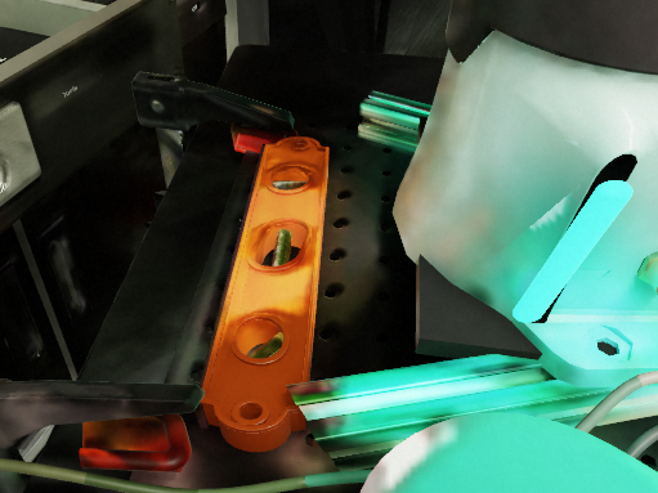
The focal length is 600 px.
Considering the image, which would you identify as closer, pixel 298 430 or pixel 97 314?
pixel 298 430

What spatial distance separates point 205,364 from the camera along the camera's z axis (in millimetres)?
228

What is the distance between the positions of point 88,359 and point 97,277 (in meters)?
0.750

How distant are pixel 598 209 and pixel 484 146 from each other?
5.2 cm

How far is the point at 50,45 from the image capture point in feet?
1.266

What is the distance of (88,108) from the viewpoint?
1.387ft

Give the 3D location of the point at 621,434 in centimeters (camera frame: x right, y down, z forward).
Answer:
(11.3, 7.3, 23.2)

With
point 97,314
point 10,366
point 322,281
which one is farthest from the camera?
point 97,314

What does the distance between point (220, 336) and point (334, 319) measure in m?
0.057

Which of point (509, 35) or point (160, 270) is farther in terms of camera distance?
point (160, 270)

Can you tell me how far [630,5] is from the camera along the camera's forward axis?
0.165 meters

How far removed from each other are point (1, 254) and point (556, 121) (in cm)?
74.8

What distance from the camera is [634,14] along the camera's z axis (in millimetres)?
166

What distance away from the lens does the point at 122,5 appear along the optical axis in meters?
0.441

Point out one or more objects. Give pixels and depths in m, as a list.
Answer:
- spirit level (256,395): 0.219 m

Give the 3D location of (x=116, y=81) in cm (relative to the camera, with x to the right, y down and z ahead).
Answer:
(-15.7, -12.2, 44.5)

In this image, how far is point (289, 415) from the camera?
0.707 ft

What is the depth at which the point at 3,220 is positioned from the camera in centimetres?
37.5
